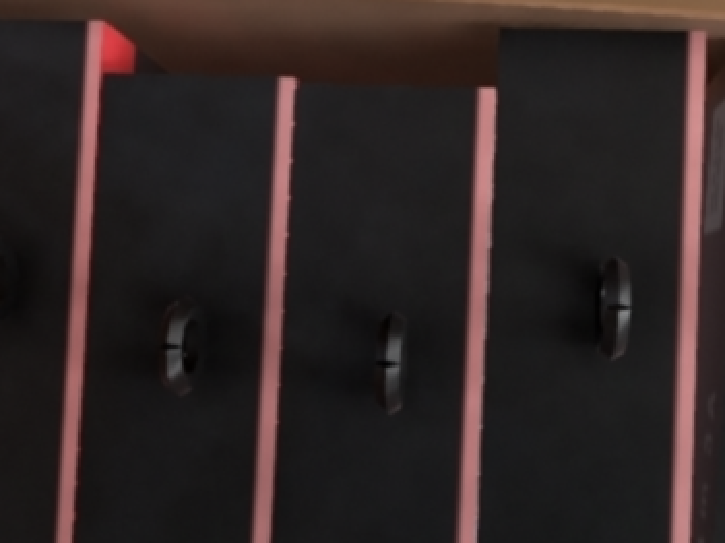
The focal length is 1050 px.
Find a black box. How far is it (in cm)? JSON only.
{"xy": [211, 335], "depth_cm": 14.6}
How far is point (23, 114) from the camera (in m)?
0.151
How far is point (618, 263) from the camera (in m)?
0.131
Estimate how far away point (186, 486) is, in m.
0.145
